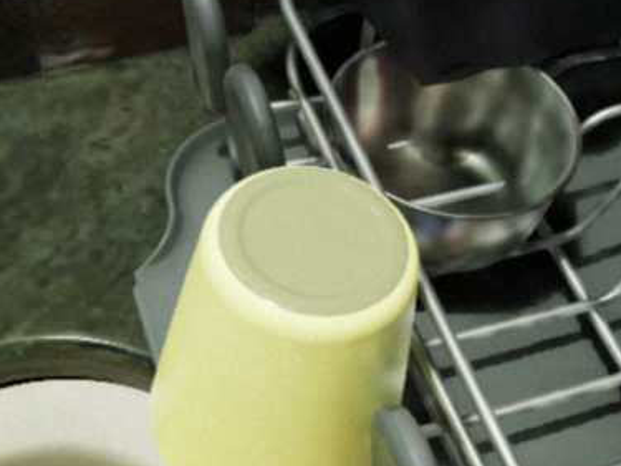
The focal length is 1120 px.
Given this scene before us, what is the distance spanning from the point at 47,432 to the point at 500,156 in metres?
0.21

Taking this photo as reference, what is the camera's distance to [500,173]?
0.44 meters

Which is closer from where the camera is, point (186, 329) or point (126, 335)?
point (186, 329)

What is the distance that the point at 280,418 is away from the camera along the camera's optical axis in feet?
0.95

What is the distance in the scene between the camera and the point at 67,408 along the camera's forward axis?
1.471 feet

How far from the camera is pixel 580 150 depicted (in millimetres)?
386

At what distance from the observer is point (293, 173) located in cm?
29.8

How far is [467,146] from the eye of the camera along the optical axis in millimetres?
443

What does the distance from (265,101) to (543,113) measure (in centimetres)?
13.5

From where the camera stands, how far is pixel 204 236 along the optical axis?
285 mm

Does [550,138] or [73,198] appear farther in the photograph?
[73,198]

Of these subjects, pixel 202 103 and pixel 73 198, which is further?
pixel 73 198

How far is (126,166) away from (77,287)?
6.8 cm

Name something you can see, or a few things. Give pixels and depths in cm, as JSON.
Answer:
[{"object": "yellow cup", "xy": [247, 397], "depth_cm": 28.8}]

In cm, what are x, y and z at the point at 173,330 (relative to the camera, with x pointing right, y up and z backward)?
(-3.8, -2.7, -31.1)

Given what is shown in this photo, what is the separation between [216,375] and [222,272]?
3.1cm

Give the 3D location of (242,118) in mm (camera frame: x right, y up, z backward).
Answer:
(-20, 33, -325)

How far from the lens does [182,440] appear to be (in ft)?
1.04
